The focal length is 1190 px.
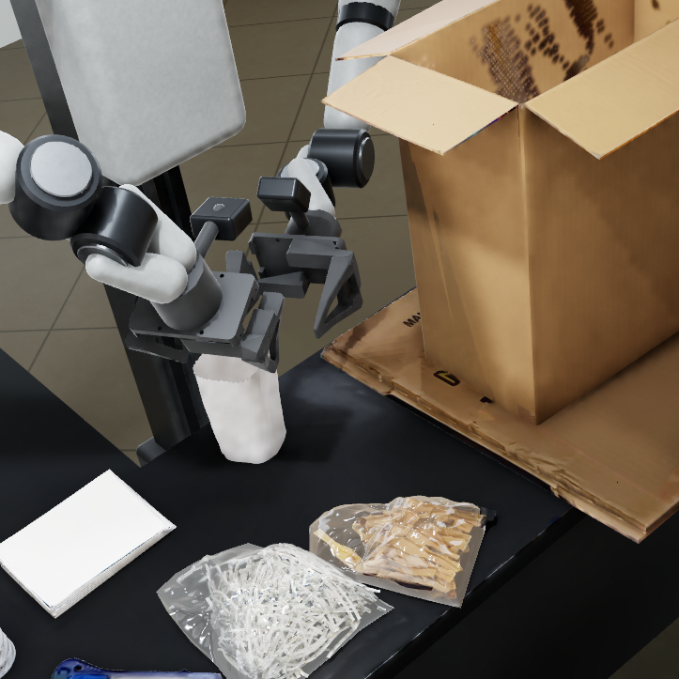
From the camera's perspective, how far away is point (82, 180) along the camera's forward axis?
88.7cm

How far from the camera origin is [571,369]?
109.7cm

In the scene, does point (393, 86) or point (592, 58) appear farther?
point (592, 58)

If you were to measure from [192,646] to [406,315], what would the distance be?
45.5cm

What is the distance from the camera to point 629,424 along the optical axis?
108.6 centimetres

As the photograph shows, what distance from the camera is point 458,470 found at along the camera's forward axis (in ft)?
3.58

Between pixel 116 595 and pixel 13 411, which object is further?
pixel 13 411

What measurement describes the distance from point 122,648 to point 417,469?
1.031 ft

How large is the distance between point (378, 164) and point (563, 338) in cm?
180.0

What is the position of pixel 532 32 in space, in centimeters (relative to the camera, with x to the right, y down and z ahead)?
(17.4, -27.7, 111.0)

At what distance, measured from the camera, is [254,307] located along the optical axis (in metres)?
2.43

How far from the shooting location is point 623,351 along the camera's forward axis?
3.732 ft

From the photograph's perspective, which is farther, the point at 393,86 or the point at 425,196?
the point at 425,196

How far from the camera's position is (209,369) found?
3.709 ft

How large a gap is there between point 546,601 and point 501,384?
209 mm

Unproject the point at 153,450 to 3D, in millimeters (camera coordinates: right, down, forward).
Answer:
(-263, 157, 1673)

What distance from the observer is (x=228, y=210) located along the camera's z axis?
3.411 ft

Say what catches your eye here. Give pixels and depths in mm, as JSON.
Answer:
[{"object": "flat cardboard sheet", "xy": [667, 434], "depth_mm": 1069}, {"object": "brown cardboard box", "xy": [654, 107], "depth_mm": 908}]
